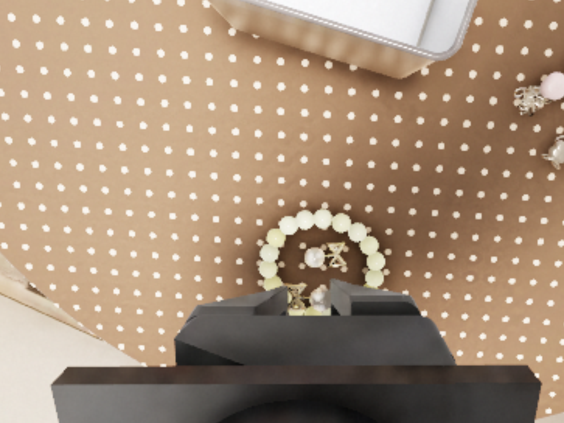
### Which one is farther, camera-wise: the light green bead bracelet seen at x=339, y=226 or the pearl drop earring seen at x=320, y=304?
The light green bead bracelet

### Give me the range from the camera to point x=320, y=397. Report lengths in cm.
7.8 centimeters

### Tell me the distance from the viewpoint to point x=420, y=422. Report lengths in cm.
7.8 centimeters

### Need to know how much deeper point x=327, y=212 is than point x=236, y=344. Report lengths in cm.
10.3 centimeters

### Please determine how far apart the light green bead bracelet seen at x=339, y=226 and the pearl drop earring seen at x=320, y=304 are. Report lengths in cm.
4.5 centimeters

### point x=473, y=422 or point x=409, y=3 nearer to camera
Point x=473, y=422

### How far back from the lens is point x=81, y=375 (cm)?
8.5 centimeters

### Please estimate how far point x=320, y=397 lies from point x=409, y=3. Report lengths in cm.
18.0 centimeters

